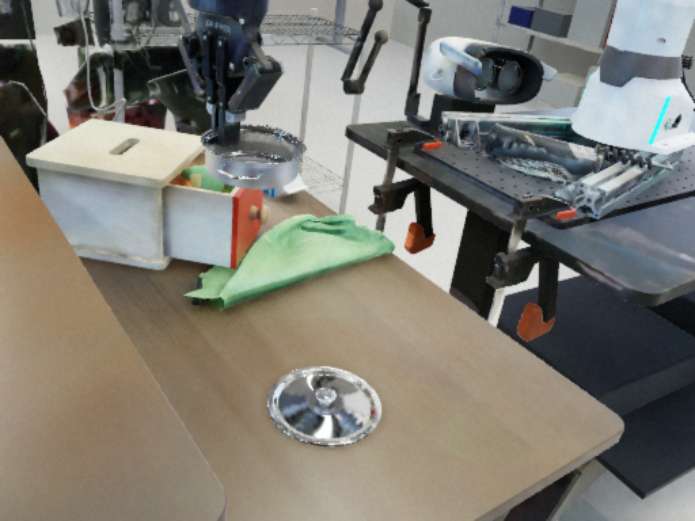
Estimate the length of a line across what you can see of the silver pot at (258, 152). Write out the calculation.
Physical span ~ 8.9 cm
Edge pixels: (205, 157), (301, 157)
Span in the image = 301 - 205 = 96 px
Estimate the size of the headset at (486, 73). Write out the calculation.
Physical span ~ 20.8 cm
Edge pixels: (424, 60), (541, 85)
Span in the image = sqrt((541 - 424)**2 + (85 - 60)**2) = 120 px
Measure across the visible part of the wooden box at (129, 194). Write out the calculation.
Physical span ~ 24.8 cm
Edge pixels: (38, 179), (268, 218)
Span in the image = sqrt((268 - 38)**2 + (218 - 179)**2) = 233 px
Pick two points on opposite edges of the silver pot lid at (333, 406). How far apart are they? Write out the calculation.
Physical span ~ 9.8 cm
Edge pixels: (267, 406), (381, 406)
Span in the image = 381 - 267 = 114 px
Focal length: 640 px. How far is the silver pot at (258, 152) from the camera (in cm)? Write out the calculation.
Distance = focal length * physical span / span in the image = 640 * 8.9 / 96 = 59.3 cm
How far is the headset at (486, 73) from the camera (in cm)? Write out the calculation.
Distance = focal length * physical span / span in the image = 640 * 20.8 / 120 = 110.9 cm
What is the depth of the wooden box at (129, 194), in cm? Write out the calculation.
Distance = focal length * physical span / span in the image = 640 * 24.8 / 233 = 68.1 cm
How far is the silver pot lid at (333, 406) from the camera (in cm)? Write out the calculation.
Distance = focal length * physical span / span in the image = 640 * 9.8 / 114 = 55.0 cm
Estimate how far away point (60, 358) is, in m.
0.374
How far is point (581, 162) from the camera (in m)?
0.930
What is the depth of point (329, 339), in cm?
63.6
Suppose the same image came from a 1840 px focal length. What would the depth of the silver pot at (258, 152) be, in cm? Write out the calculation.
Distance = focal length * physical span / span in the image = 1840 * 8.9 / 96 = 170.6 cm
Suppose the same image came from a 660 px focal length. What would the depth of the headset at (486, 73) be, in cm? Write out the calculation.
Distance = focal length * physical span / span in the image = 660 * 20.8 / 120 = 114.4 cm
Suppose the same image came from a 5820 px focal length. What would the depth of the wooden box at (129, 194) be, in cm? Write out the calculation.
Distance = focal length * physical span / span in the image = 5820 * 24.8 / 233 = 619.5 cm
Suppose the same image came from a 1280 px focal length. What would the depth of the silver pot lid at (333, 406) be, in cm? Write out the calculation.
Distance = focal length * physical span / span in the image = 1280 * 9.8 / 114 = 110.0 cm
